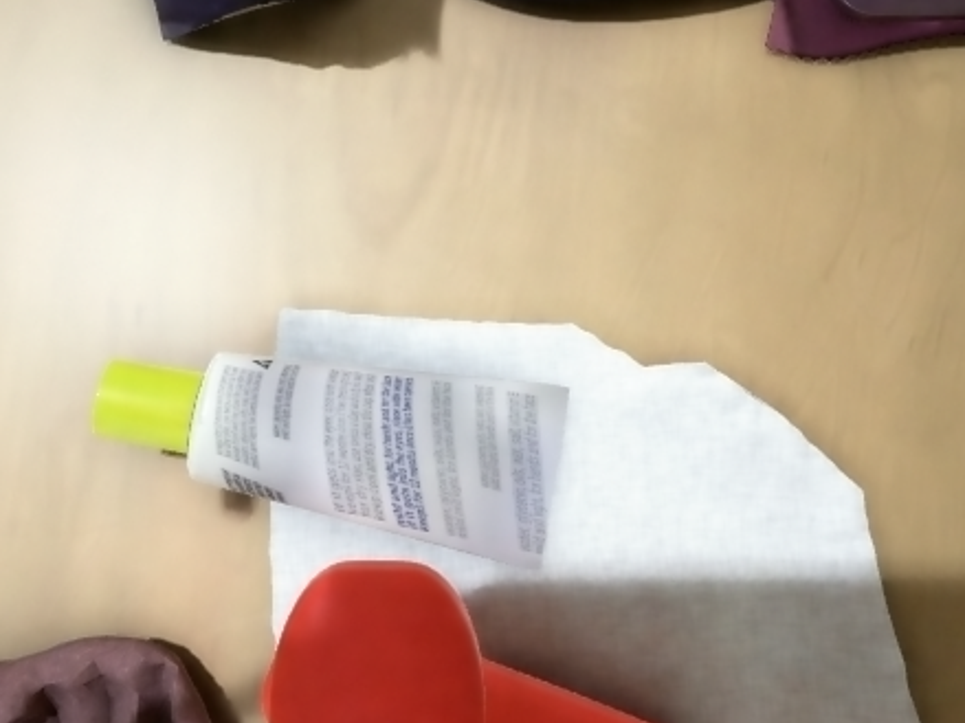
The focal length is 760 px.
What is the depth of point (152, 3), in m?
0.232
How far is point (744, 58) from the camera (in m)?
0.230
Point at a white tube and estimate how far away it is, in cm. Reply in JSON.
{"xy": [504, 436], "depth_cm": 21.0}
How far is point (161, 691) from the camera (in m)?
0.204
